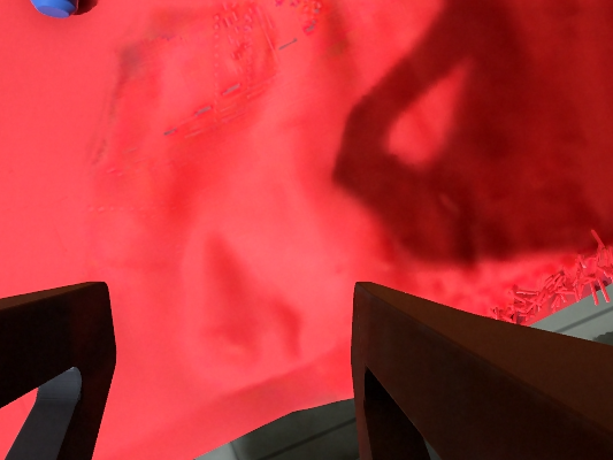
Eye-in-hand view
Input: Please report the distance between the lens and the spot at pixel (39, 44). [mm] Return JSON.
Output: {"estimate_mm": 153}
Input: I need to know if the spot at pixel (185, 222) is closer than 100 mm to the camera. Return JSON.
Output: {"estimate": false}
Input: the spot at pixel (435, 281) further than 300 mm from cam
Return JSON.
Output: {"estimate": false}
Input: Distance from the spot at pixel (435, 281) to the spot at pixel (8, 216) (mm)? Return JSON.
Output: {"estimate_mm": 115}
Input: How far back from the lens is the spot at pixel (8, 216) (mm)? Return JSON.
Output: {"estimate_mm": 150}
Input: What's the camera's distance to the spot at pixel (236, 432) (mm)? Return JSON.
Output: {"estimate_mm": 155}
